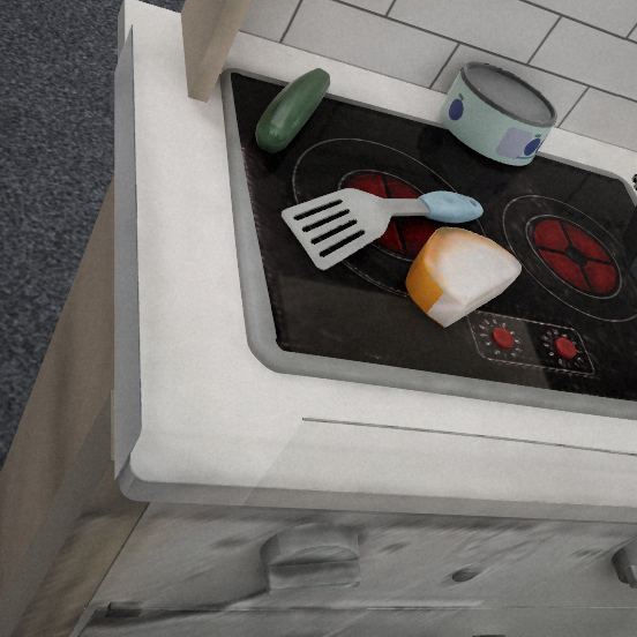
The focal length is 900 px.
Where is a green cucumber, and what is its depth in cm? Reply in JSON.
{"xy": [295, 104], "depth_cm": 43.7}
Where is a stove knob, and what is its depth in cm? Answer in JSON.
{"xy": [297, 567], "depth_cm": 37.3}
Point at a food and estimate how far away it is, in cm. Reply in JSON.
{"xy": [466, 276], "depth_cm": 40.6}
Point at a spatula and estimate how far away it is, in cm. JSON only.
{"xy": [373, 218], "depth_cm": 41.0}
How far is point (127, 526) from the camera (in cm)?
34.4
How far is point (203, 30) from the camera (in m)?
0.435
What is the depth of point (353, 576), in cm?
37.6
